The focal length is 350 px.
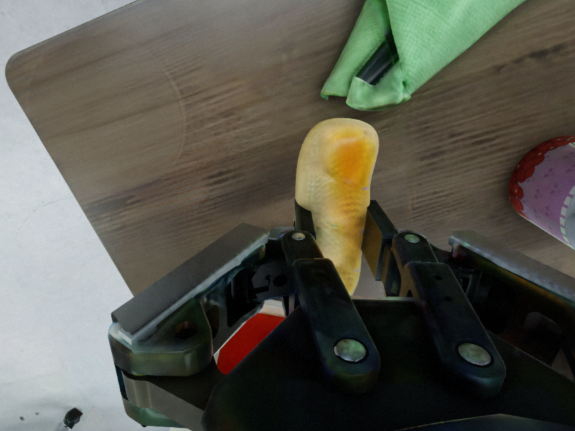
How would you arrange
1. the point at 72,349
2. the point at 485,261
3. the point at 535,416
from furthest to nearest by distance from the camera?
1. the point at 72,349
2. the point at 485,261
3. the point at 535,416

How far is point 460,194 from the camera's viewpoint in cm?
25.3

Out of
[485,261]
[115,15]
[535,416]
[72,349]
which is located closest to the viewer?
[535,416]

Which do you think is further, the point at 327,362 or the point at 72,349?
the point at 72,349

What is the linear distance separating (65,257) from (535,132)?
122.1cm

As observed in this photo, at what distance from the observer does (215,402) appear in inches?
2.73

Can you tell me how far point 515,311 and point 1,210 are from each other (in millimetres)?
1300

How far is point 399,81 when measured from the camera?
0.180m

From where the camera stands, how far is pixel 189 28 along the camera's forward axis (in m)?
0.207

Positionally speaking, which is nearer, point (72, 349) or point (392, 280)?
point (392, 280)

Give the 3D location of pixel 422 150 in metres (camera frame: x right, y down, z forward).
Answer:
(0.090, -0.045, 0.240)

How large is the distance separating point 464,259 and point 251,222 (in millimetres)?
165

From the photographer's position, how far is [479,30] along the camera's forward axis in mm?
190

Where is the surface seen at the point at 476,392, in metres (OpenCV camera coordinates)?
(0.037, 0.034, 0.071)

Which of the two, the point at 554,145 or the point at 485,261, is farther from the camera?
the point at 554,145

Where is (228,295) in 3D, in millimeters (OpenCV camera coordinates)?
(-22, 29, 127)

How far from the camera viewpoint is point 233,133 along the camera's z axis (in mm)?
233

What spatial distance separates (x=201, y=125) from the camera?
0.756ft

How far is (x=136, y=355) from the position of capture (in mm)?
76

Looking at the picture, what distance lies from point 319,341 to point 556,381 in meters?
0.050

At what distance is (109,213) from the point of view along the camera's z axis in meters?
0.254

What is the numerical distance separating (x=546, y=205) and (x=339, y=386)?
0.683ft

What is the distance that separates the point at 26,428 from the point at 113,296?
79.6 cm
